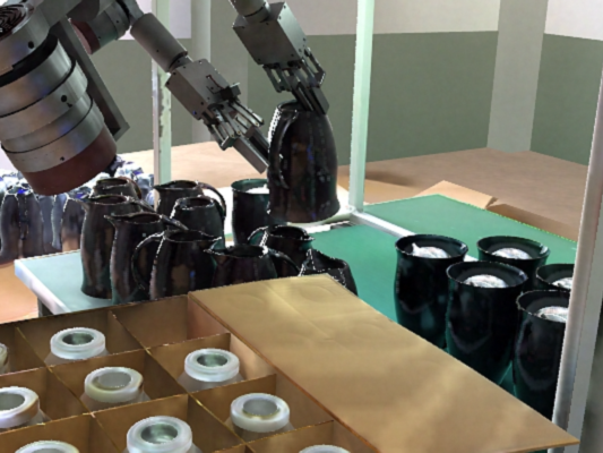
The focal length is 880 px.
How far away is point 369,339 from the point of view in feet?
3.441

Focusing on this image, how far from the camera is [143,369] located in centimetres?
96.8

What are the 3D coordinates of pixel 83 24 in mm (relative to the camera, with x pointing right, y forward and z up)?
(-346, 1395, 320)

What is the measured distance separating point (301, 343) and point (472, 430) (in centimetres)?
23.2

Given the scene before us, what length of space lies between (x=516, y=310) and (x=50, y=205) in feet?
5.623

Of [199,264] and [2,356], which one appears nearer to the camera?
[2,356]

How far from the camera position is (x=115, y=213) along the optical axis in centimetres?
171.7

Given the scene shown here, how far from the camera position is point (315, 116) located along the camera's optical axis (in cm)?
144.1

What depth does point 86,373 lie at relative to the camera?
3.053 feet

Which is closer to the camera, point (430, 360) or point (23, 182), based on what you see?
point (430, 360)

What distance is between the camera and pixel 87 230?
1726 millimetres

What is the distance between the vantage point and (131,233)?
5.266 ft

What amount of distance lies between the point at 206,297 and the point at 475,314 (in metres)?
0.495

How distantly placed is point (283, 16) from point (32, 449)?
76.0 centimetres

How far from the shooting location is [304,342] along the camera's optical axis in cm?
101.2

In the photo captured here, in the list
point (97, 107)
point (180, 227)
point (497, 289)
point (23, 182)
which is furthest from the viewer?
point (23, 182)

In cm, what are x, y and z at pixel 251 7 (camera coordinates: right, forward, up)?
(-7.2, 127.1, 31.7)
